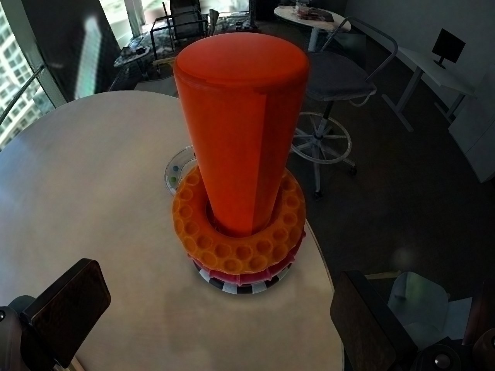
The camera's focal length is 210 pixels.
### If I'm looking through this camera, how far away is the orange ring seen at (241, 256)? Roughly is fine.
approximately 11 cm

### Identify whether point (313, 266) is left or right of the gripper in the image.
right

### Determine whether point (158, 185) is positioned to the right of the gripper in the frame. (yes/no)
no

### what's the forward distance to point (313, 266) from the fingertips along the tool axis
Roughly is fine.
approximately 12 cm

